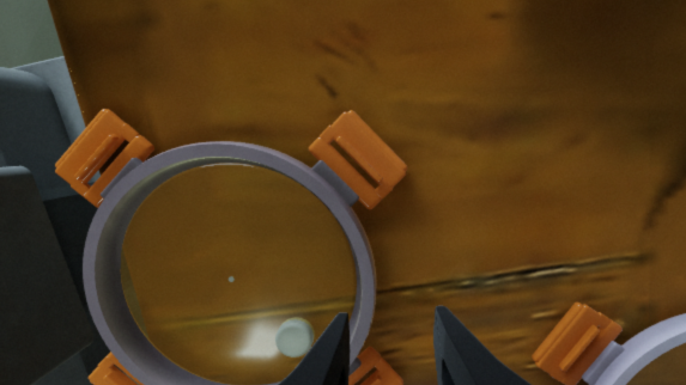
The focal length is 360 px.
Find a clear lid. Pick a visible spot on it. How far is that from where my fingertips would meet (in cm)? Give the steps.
Where the fingertips would meet: at (391, 327), depth: about 10.9 cm
Clear lid: at (218, 307), depth: about 15.3 cm
Forward = object depth - fingertip depth = 15.3 - 10.9 = 4.4 cm
Right of the fingertips: about -7.3 cm
Down from the fingertips: about 0.8 cm
Straight-line distance = sqrt(forward^2 + right^2 + down^2) = sqrt(4.4^2 + (-7.3)^2 + 0.8^2) = 8.6 cm
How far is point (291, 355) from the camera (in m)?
0.15
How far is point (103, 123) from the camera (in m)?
0.14
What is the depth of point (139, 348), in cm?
15.5
